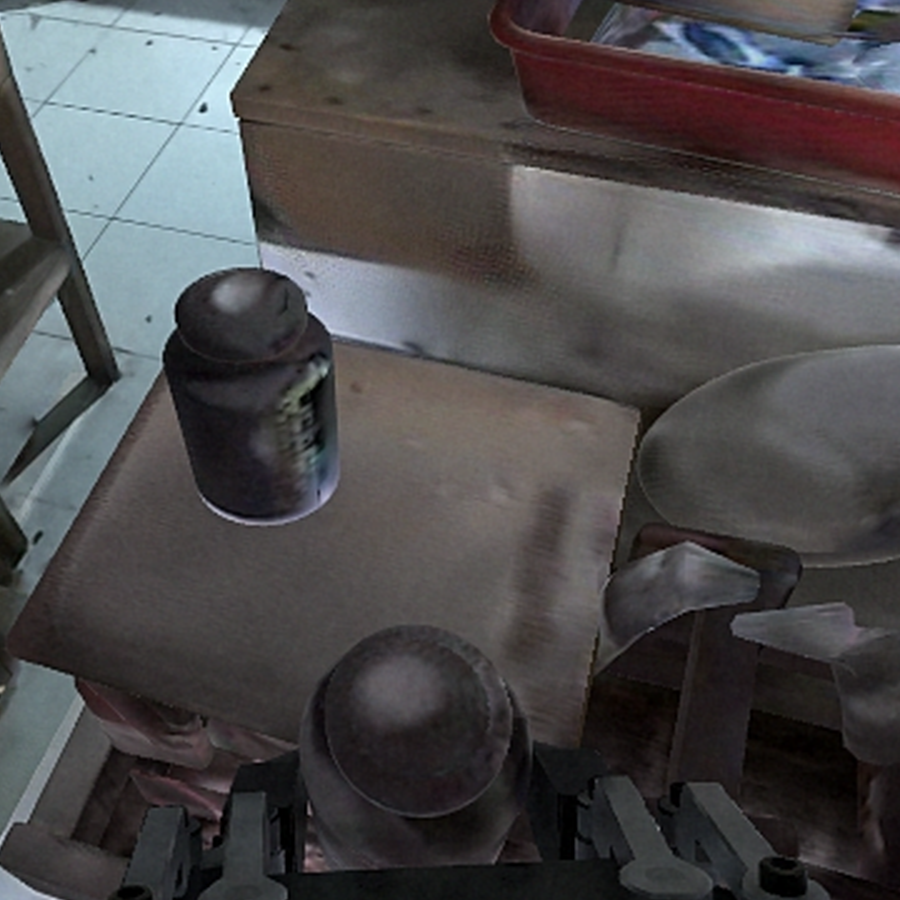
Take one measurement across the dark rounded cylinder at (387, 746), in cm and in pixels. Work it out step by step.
True span ≈ 4.8 cm
Endpoints: (300, 751), (532, 740)
Apparent span = √((532 - 300)² + (751 - 740)²) = 232 px
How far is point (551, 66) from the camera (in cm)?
43.8
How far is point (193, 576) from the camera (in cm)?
32.3
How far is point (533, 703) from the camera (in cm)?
29.4
